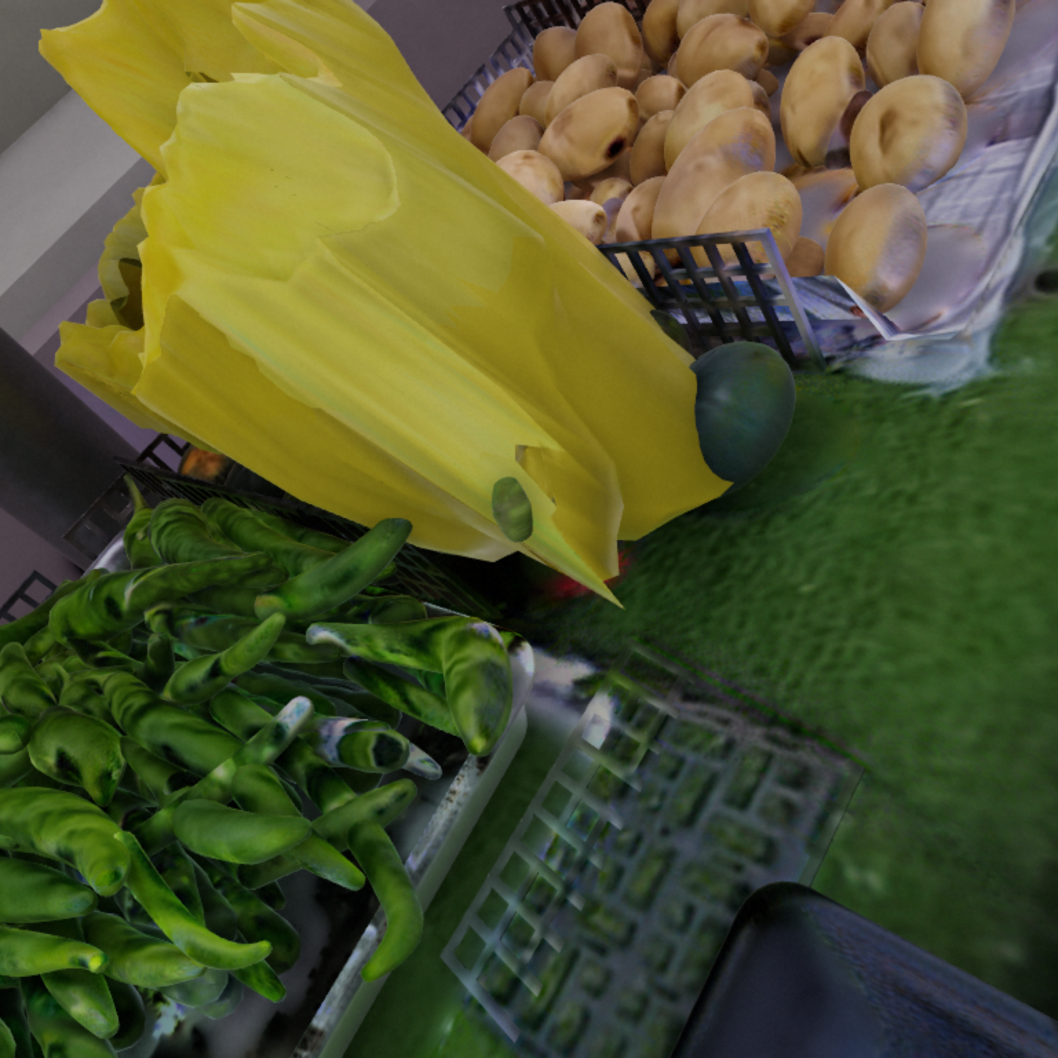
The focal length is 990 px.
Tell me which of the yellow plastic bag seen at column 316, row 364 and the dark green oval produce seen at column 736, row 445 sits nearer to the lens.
yellow plastic bag
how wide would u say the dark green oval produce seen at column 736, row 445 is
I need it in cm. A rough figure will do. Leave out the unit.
6
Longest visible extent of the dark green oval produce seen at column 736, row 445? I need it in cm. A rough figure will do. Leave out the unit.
8
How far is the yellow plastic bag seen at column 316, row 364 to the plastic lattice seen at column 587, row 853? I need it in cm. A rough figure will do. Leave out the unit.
28
